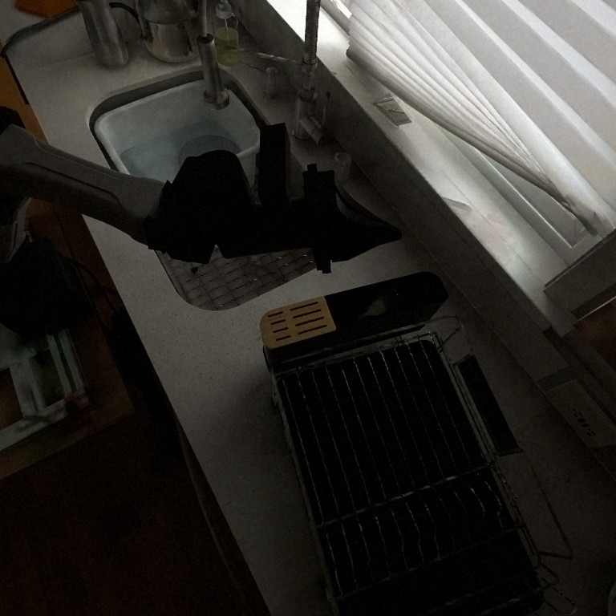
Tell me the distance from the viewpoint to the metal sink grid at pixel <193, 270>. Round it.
1.10 metres
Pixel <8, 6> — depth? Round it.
1.17 metres
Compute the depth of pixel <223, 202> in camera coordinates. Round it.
0.39 metres
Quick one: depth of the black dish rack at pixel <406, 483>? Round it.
0.66 metres
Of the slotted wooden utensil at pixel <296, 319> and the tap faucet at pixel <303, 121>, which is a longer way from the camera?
The tap faucet
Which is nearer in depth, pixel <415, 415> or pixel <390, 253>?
Pixel <415, 415>
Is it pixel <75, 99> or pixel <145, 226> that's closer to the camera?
Pixel <145, 226>
